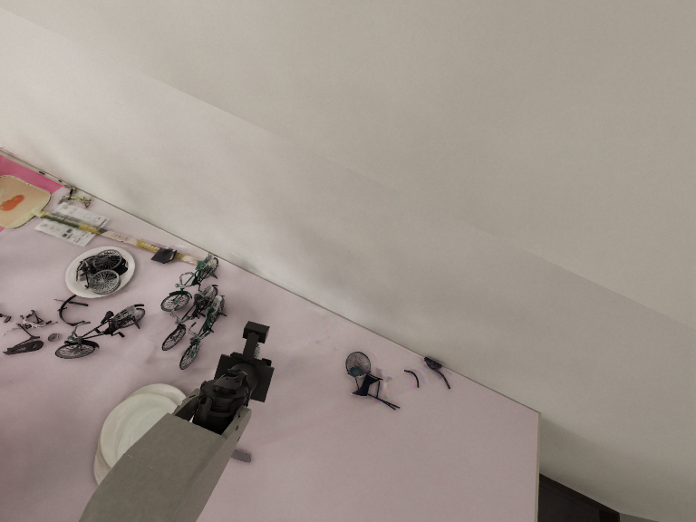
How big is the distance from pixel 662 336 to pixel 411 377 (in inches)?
19.81

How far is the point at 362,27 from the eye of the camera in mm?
282

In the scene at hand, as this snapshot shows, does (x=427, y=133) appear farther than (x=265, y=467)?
No

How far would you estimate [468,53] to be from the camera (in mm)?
266

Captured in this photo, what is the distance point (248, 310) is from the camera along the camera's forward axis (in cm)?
79.4

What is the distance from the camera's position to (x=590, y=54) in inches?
9.27

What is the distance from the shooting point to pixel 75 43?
441 mm

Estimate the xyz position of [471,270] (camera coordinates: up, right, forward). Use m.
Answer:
(-0.016, 0.202, 0.483)

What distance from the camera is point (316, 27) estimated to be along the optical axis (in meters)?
0.297

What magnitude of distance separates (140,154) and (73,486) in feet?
2.144

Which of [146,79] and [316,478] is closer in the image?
[146,79]

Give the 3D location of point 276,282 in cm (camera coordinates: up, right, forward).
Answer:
(-6.0, -20.1, 83.7)

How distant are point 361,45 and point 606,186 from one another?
289 mm

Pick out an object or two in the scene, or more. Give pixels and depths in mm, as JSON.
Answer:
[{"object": "half-built bicycle", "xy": [354, 372], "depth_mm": 761}, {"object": "white plate", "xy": [72, 270], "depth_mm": 745}, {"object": "beige fly swatter", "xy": [27, 200], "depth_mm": 822}, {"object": "instruction sheet", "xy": [48, 226], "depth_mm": 798}, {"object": "green bicycle", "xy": [210, 311], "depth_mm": 682}]

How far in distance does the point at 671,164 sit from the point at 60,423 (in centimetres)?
103.1

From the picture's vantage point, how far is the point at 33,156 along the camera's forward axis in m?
0.825

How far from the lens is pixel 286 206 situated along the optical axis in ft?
1.788
